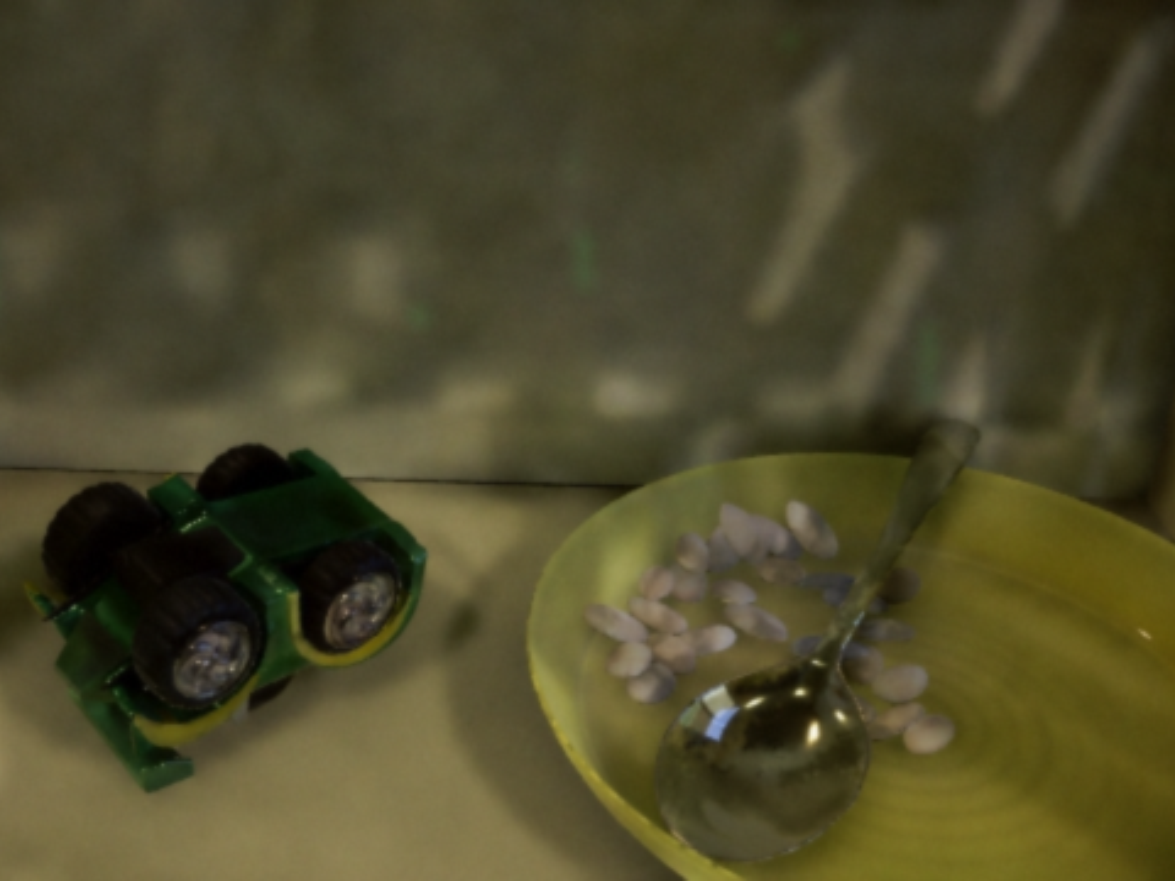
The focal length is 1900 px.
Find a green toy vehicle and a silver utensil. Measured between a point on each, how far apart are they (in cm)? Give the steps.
Green toy vehicle: at (258, 527), depth ≈ 42.7 cm
Silver utensil: at (728, 759), depth ≈ 42.3 cm
Offset across the image ≈ 11.7 cm
Depth offset = 42.7 − 42.3 = 0.4 cm
Distance = √(offset across the image² + depth offset²) = √(11.7² + 0.4²) = 11.7 cm
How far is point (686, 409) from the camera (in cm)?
52.3
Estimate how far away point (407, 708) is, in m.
0.44
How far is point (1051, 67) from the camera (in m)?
0.48
